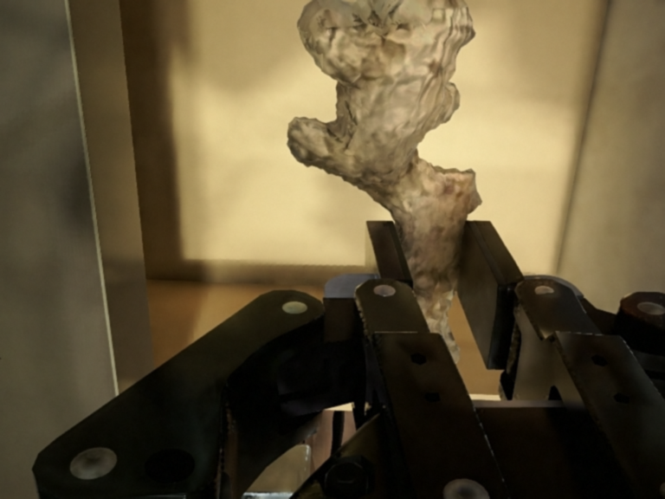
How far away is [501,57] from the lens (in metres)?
0.328

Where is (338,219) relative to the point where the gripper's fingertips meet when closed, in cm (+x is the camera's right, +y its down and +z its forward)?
(-2.1, -1.8, 19.4)

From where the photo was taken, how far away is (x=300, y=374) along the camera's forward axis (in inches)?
4.76

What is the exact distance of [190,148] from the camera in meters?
0.351

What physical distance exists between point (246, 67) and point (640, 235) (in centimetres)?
20.3

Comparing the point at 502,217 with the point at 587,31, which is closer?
the point at 587,31

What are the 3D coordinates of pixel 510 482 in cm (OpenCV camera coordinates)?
(2.3, 3.0, 8.5)

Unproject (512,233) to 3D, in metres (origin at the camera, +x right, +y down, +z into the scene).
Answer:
(0.102, -0.009, 0.368)

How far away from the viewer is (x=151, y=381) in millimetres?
99

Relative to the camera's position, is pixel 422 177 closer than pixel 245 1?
Yes

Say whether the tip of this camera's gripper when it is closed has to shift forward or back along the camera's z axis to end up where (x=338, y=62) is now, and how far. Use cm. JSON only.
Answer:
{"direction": "back", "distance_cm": 4.3}

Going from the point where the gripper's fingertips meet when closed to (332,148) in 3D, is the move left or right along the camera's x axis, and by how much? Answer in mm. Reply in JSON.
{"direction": "left", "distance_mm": 24}

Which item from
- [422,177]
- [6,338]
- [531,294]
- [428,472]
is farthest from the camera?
[6,338]

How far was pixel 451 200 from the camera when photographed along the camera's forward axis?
164 mm

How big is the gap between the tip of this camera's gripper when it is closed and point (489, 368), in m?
0.040

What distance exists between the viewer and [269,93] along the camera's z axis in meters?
0.338

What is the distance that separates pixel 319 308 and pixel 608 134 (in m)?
0.242

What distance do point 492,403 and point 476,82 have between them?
0.262m

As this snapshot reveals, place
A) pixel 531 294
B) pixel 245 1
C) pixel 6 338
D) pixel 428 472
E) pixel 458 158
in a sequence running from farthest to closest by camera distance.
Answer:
pixel 458 158
pixel 245 1
pixel 6 338
pixel 531 294
pixel 428 472

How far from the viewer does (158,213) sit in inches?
14.46

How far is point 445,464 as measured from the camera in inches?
3.07

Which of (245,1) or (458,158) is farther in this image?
(458,158)

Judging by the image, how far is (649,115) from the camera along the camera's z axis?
269 millimetres

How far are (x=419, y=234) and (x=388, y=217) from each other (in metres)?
0.201

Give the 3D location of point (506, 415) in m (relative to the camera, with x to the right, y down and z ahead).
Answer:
(0.026, 0.025, 0.097)

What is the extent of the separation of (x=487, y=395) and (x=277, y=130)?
171mm

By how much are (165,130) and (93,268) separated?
173 mm
